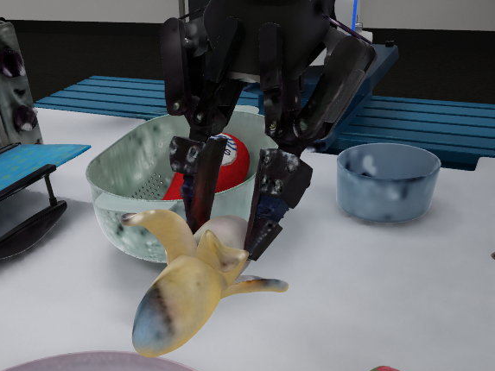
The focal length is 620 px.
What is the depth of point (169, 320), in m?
0.348
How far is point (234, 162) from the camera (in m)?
0.699
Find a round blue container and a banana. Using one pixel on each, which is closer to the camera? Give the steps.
Round blue container: pixel (362, 194), depth ≈ 67.5 cm
Banana: pixel (188, 293), depth ≈ 35.7 cm
Comparison: 35.7 < 67.5
Closer to the camera: banana
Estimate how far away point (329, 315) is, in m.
0.548
